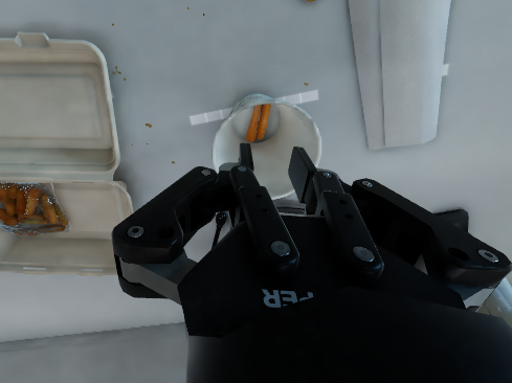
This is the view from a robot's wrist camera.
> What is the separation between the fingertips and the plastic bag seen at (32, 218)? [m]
0.339 m
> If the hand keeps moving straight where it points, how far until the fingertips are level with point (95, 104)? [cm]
13.8 cm
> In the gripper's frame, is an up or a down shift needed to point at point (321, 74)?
up
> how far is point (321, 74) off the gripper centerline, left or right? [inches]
right by 3.0 in
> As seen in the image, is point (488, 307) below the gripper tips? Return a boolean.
true
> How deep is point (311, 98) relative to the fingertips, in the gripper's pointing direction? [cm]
14.2 cm
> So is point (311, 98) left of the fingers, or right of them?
right
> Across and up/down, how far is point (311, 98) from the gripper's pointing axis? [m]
right by 0.069 m and up by 0.011 m
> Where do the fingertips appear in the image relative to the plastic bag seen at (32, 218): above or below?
above
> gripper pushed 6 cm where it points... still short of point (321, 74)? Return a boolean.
true
